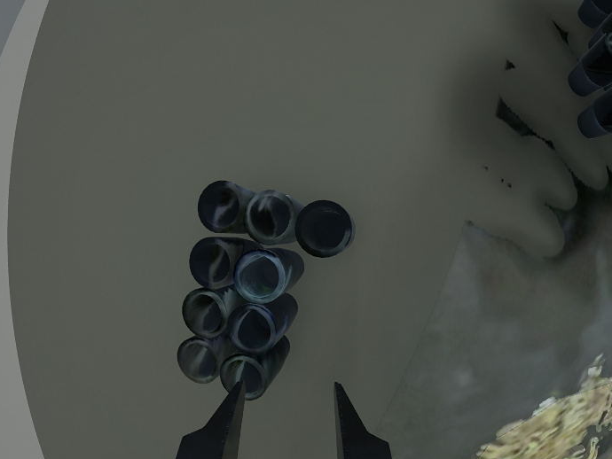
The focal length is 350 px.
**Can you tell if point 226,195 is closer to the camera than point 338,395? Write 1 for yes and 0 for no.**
0

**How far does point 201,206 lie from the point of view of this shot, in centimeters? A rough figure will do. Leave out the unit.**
15

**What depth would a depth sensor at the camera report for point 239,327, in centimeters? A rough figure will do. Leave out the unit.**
16

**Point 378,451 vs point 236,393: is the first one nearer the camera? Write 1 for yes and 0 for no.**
1

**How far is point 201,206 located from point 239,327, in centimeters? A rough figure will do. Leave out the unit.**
6

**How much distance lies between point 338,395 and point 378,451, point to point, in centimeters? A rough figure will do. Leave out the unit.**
3

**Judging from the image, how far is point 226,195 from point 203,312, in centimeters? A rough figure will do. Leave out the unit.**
6

